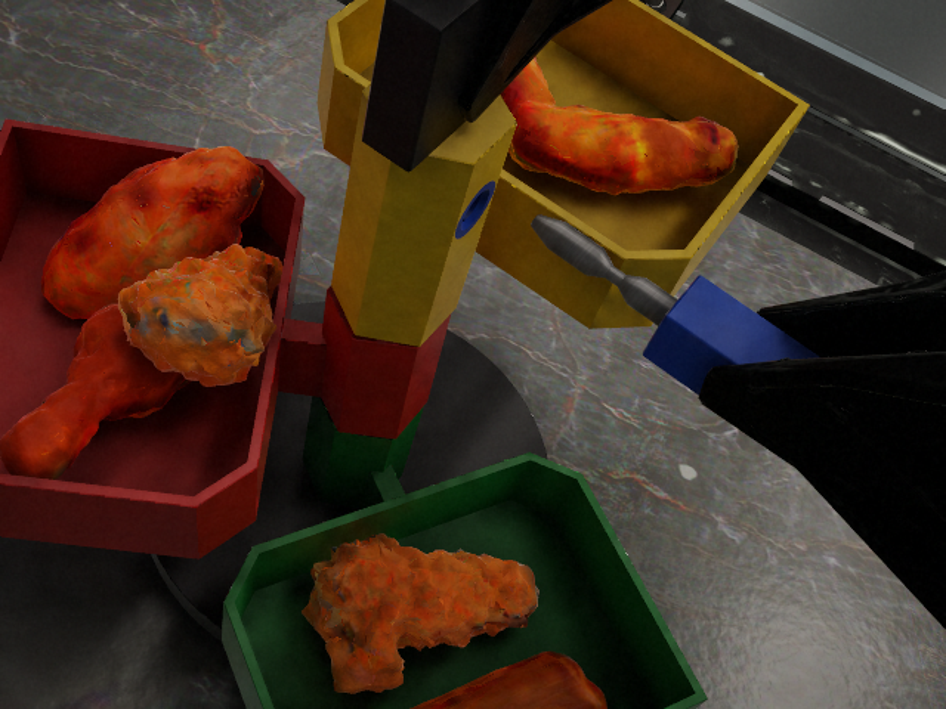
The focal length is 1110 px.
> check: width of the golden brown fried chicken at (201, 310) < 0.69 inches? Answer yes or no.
No.
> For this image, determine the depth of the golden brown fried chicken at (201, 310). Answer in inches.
11.8 inches.
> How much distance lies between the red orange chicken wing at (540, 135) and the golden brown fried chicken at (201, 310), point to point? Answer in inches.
4.5 inches.
